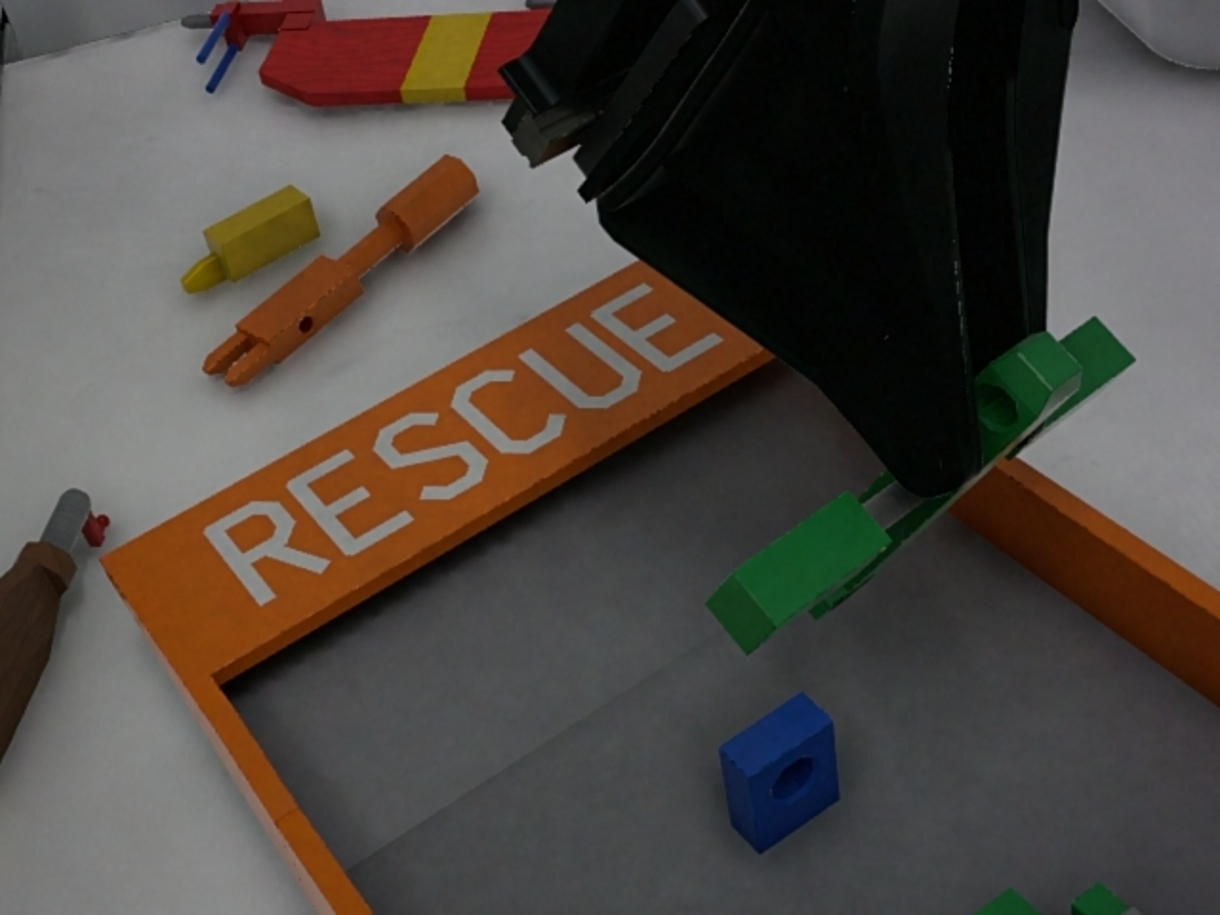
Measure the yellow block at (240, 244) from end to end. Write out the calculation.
Actual span ≈ 4.9 cm
Edges: (183, 275), (312, 207)
Apparent span = sqrt((312 - 183)^2 + (275 - 207)^2) = 146 px
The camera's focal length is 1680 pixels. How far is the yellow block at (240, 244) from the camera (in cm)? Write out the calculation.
Depth = focal length * actual span / apparent span = 1680 * 4.9 / 146 = 56.4 cm
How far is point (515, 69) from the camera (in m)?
0.283
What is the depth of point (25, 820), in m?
0.408
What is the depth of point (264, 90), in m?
0.656
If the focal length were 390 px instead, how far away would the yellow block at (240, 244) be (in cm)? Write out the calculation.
Depth = focal length * actual span / apparent span = 390 * 4.9 / 146 = 13.1 cm
